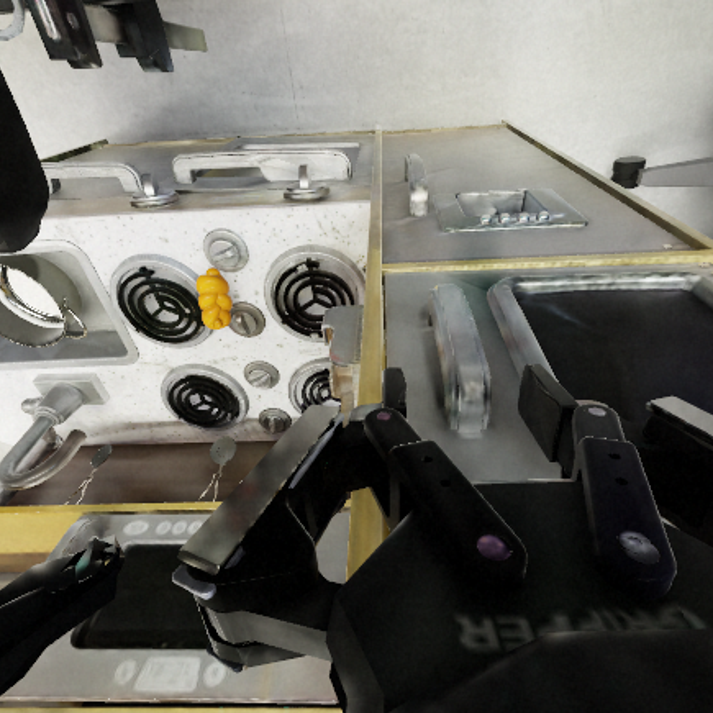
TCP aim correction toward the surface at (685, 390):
11 centimeters to the right, then 1 centimeter down
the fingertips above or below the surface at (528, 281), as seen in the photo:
Below
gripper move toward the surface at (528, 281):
7 centimeters to the right, then 2 centimeters up, then 13 centimeters forward
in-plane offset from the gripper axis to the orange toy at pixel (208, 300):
25 centimeters to the left, then 5 centimeters down
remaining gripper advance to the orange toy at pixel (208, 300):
34 centimeters
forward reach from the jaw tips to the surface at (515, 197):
38 centimeters
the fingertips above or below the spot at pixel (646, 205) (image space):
Below
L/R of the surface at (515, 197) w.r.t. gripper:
Right
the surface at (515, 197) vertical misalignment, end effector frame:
6 centimeters up
